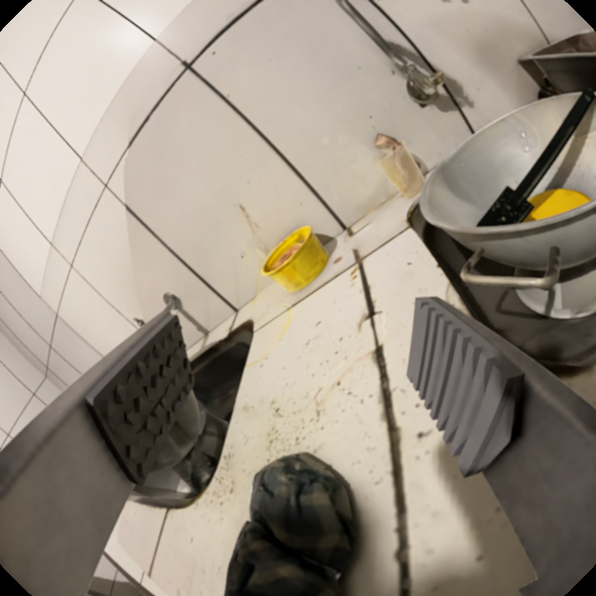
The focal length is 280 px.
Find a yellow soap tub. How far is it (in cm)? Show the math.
Position in the image: (306, 259)
Endpoints: (276, 282), (318, 240)
Size in the image = sqrt((318 - 276)**2 + (282 - 240)**2) = 59 px
Real size ~ 10.1 cm
Depth = focal length * real size / size in the image = 280 * 10.1 / 59 = 47.9 cm
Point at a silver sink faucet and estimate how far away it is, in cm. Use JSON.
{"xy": [386, 46], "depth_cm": 28.8}
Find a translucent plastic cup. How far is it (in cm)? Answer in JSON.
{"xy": [400, 158], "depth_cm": 37.1}
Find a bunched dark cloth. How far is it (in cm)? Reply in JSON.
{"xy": [296, 558], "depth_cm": 11.6}
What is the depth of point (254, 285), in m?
0.62
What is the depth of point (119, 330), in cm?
77.6
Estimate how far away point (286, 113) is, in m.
0.41
